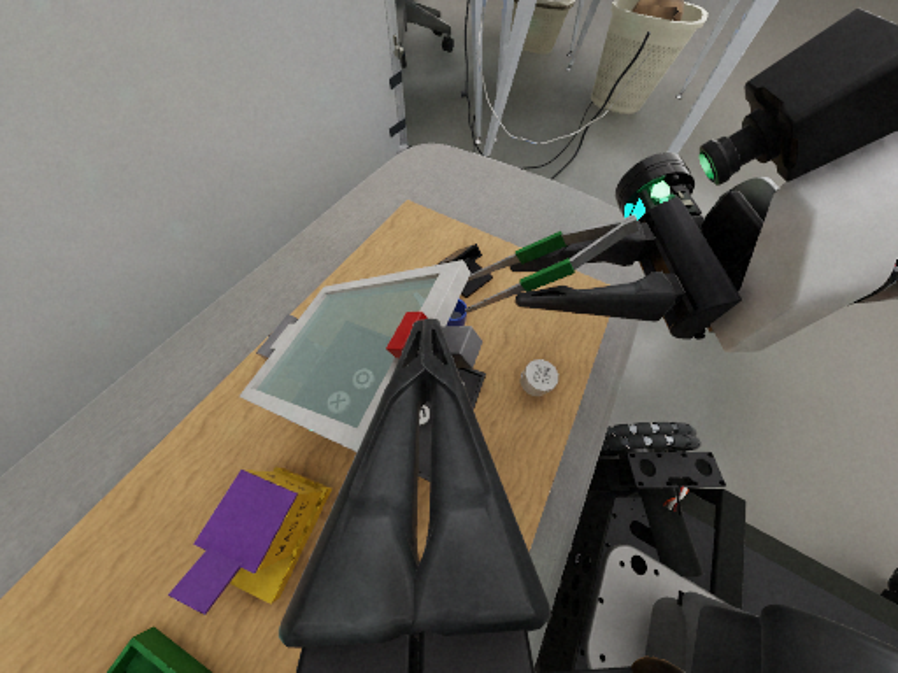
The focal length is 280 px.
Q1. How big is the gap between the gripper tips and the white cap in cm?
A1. 20.4 centimetres.

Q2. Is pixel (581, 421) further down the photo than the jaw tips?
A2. Yes.

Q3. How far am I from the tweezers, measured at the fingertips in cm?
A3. 11.0 centimetres.

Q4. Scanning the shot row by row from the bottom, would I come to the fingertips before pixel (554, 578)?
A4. No.

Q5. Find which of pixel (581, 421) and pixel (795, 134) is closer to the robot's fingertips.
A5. Pixel (795, 134).

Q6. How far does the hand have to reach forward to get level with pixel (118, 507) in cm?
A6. 0.9 centimetres.

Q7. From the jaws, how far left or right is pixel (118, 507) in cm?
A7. 26.4 centimetres to the left.

